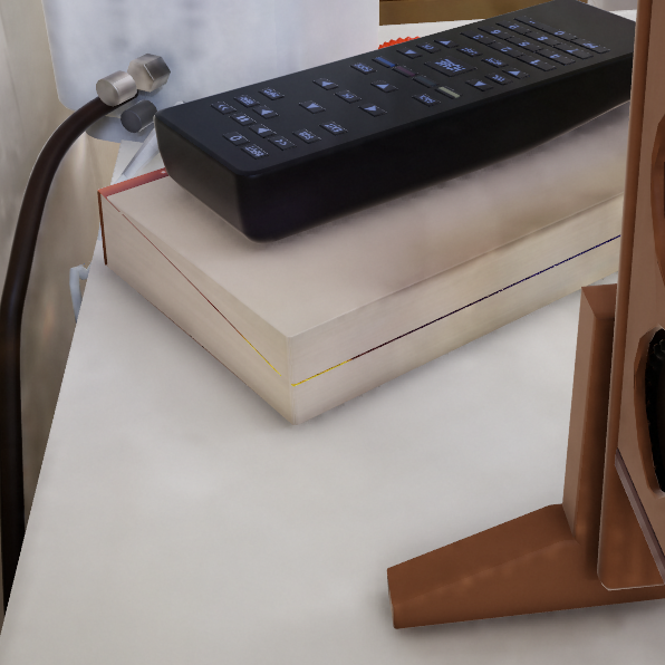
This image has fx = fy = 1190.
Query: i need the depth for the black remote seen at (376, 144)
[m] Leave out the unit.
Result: 0.325
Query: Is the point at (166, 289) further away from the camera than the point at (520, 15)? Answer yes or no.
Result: no
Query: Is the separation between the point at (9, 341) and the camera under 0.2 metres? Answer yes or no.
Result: no
